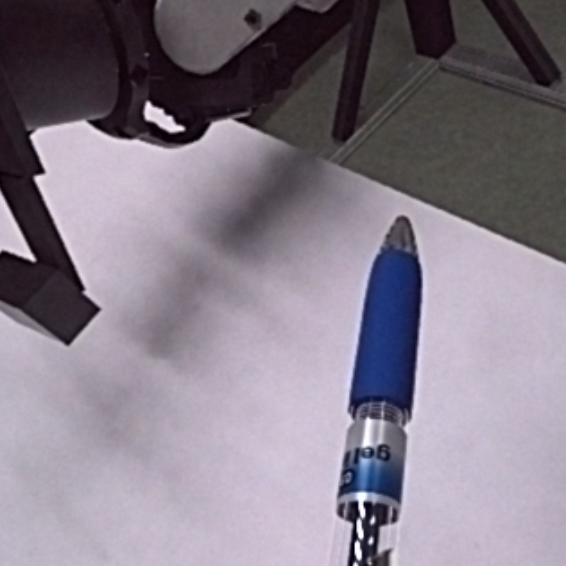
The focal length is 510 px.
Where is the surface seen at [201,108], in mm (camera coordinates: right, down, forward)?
(-30, -73, 293)

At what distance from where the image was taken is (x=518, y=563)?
0.150m

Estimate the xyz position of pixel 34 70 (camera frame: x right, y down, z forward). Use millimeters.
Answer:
(-77, -63, 233)

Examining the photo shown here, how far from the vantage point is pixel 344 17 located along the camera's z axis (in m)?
1.750

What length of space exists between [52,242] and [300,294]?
4.19 inches

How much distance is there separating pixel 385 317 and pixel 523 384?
13.1cm

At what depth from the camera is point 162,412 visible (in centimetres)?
27.6

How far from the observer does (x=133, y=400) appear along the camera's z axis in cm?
29.1

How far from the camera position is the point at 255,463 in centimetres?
23.1

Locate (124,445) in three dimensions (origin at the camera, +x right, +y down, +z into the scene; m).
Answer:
(-0.077, 0.086, 0.274)

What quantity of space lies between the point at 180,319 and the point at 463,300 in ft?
0.521

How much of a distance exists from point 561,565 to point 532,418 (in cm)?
6.0

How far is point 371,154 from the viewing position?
1.438 m

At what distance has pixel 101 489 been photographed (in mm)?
262

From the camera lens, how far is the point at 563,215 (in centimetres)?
104.8

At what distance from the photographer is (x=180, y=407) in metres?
0.273
